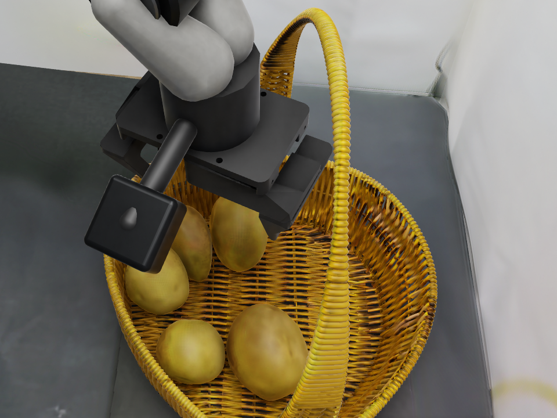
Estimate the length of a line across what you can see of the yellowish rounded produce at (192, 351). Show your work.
Real size ≈ 5.2 cm
Edge pixels: (156, 351), (225, 351)
Size in pixels = 225 − 156 = 69 px
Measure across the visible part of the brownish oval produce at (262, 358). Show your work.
Real size ≈ 6.5 cm
Edge pixels: (251, 391), (281, 309)
Size in pixels = √((281 − 251)² + (391 − 309)²) = 87 px
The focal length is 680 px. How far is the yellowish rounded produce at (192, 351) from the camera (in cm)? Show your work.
Depth = focal length × real size ÷ size in pixels = 680 × 5.2 ÷ 69 = 51.2 cm
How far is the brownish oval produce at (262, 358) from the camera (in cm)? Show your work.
Depth = focal length × real size ÷ size in pixels = 680 × 6.5 ÷ 87 = 50.8 cm
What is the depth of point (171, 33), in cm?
32.6
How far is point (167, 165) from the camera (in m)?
0.365
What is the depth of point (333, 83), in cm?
31.7
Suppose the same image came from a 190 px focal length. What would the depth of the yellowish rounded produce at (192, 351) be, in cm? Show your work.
Depth = focal length × real size ÷ size in pixels = 190 × 5.2 ÷ 69 = 14.3 cm
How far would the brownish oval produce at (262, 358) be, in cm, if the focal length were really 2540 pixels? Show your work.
Depth = focal length × real size ÷ size in pixels = 2540 × 6.5 ÷ 87 = 189.8 cm
